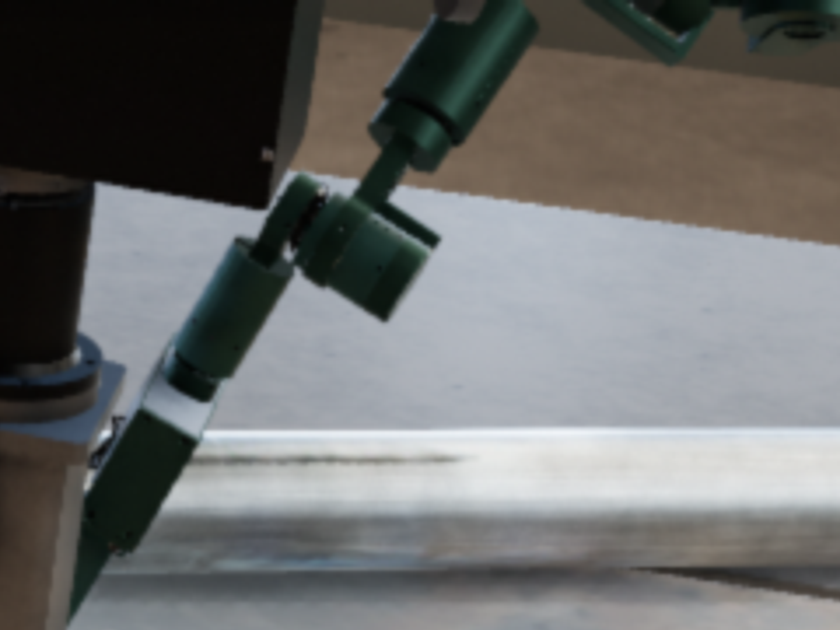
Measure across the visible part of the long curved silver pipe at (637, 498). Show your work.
True span ≈ 9.6 cm
Edge pixels: (637, 430), (637, 566)
Span in the image = 566 - 430 = 136 px
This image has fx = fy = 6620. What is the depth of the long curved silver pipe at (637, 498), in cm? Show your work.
Distance = focal length * true span / span in the image = 6620 * 9.6 / 136 = 467.3 cm
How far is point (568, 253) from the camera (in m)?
5.379
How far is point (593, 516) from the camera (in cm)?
465.9
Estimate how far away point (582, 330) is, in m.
5.204
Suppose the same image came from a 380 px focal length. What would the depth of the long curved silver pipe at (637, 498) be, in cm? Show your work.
Distance = focal length * true span / span in the image = 380 * 9.6 / 136 = 26.8 cm
